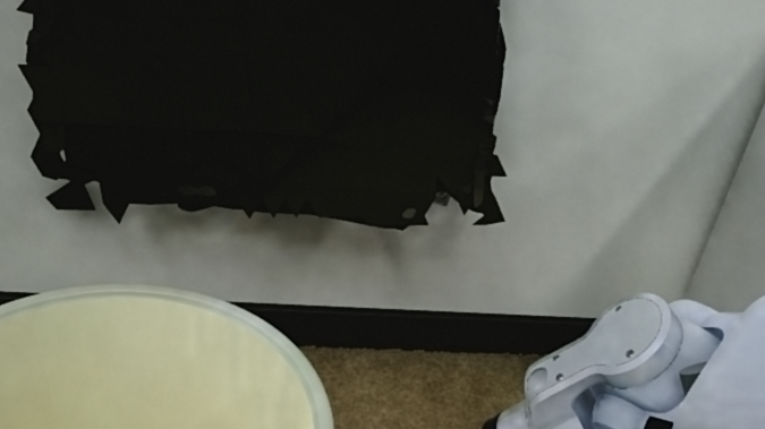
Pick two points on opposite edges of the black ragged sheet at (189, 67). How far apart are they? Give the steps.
True size ≈ 34.3 cm
Opposite edges: (19, 67), (502, 67)
Apparent size = 502 − 19 = 483 px
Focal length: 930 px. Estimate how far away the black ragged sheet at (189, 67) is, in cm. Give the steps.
Depth = focal length × true size ÷ apparent size = 930 × 34.3 ÷ 483 = 66.0 cm
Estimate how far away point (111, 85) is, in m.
0.668
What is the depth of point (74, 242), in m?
0.867
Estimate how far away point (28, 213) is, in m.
0.840
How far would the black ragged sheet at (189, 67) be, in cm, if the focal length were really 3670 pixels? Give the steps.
Depth = focal length × true size ÷ apparent size = 3670 × 34.3 ÷ 483 = 260.6 cm
